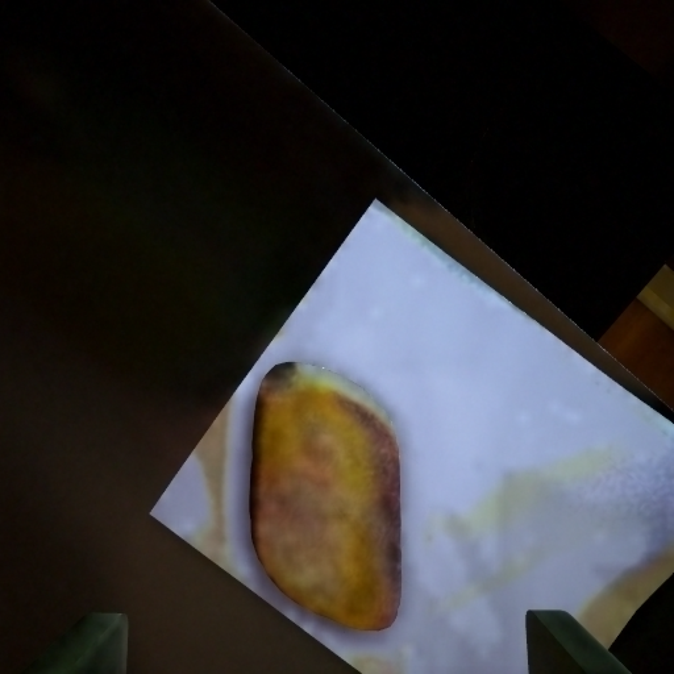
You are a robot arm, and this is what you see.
Point (46, 285) lies roughly 18.0 cm from the fingertips.
Point (41, 428) lies roughly 15.3 cm from the fingertips.
Point (427, 427) lies roughly 9.6 cm from the fingertips.
